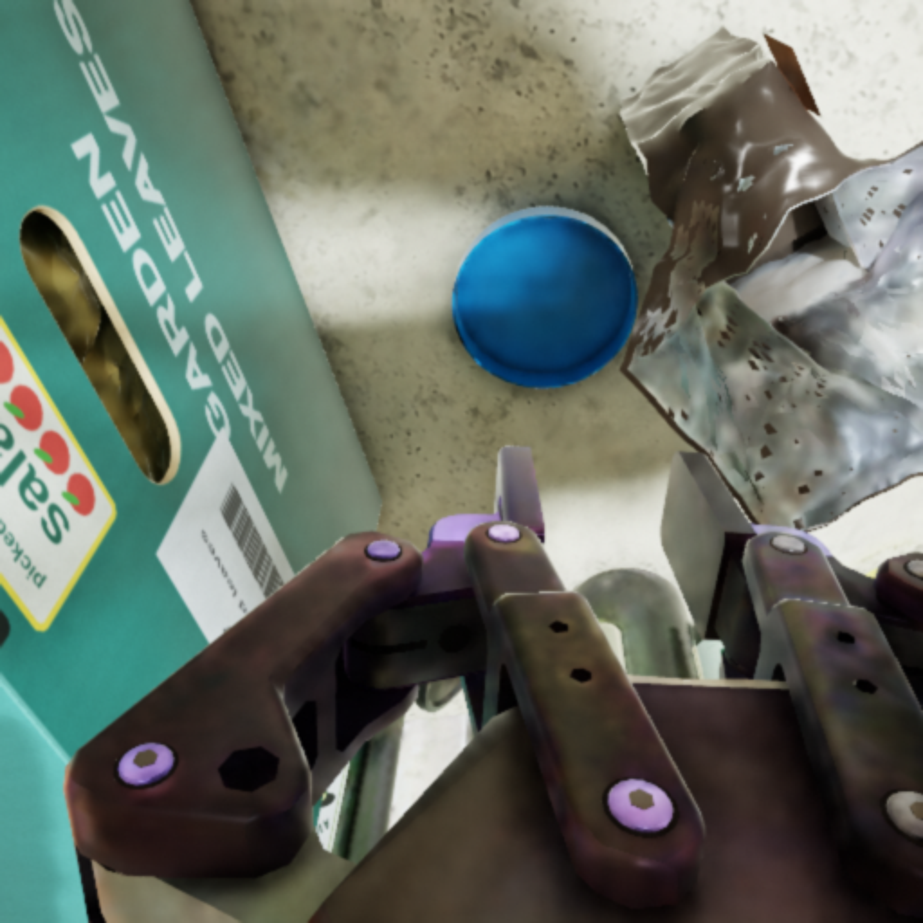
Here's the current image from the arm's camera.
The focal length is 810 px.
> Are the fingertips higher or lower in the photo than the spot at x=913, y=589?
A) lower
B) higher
B
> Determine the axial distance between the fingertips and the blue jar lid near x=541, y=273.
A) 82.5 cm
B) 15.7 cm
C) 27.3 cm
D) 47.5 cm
C
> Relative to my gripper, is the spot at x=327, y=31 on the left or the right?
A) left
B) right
A
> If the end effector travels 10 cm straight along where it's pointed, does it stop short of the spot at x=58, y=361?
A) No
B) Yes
A
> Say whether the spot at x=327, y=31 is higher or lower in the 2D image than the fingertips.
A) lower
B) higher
B
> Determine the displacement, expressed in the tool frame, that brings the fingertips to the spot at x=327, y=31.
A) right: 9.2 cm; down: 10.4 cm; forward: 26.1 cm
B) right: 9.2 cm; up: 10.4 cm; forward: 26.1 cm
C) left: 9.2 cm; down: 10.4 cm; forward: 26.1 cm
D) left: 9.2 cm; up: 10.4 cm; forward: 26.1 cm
D
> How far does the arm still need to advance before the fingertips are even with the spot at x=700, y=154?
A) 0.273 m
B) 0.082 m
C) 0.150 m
C
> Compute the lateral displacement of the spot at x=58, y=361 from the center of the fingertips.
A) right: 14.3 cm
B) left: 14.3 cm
B
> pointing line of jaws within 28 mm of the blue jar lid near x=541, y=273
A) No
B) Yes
B
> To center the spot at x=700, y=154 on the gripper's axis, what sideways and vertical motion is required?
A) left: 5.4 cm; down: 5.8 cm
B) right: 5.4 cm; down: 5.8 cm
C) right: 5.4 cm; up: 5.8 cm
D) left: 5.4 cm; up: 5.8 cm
C
